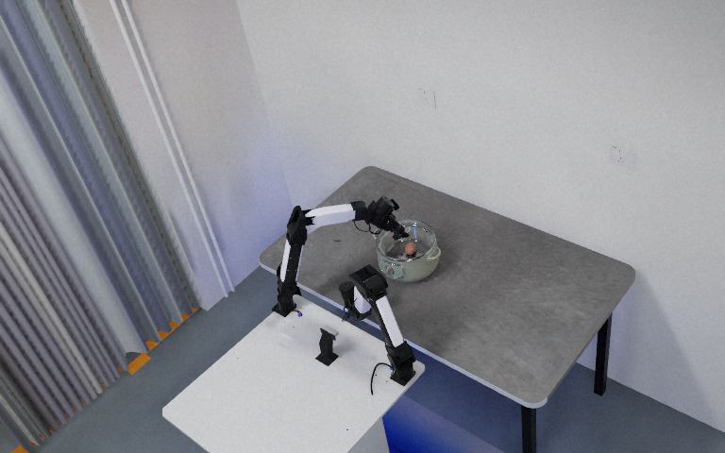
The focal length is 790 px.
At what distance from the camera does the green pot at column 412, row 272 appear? about 3.08 meters
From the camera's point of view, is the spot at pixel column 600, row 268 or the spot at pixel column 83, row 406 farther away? the spot at pixel column 83, row 406
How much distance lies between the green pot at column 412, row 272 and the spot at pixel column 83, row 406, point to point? about 1.92 meters
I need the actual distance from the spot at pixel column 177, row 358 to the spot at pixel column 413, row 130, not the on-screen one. about 1.72 meters
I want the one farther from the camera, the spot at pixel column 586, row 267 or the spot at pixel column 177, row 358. the spot at pixel column 177, row 358
